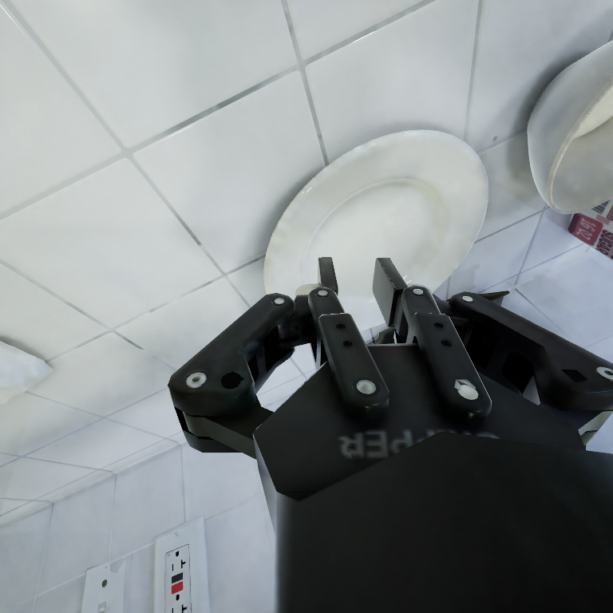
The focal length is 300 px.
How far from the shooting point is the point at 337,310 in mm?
115

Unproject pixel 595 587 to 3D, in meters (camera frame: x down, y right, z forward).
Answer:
(0.028, 0.029, 0.030)

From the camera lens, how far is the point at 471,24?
7.22 inches

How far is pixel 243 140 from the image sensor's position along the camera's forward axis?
0.19 meters

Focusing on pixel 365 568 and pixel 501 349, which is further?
pixel 501 349

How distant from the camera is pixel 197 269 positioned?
0.812 ft

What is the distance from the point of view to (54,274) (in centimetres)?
21.3

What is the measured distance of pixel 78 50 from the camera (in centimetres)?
14.0

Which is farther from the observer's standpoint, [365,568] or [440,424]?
[440,424]

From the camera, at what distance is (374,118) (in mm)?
205

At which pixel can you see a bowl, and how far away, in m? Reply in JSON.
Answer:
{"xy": [566, 108], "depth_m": 0.194}

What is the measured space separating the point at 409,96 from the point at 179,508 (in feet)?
1.72

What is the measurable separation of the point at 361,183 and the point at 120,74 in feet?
0.49

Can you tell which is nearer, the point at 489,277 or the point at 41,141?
the point at 41,141

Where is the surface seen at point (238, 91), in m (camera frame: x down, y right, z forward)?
(-0.122, -0.039, 0.171)

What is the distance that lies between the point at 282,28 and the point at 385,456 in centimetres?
20.2

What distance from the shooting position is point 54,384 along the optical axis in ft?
0.95

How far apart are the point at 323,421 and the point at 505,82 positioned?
0.27 metres
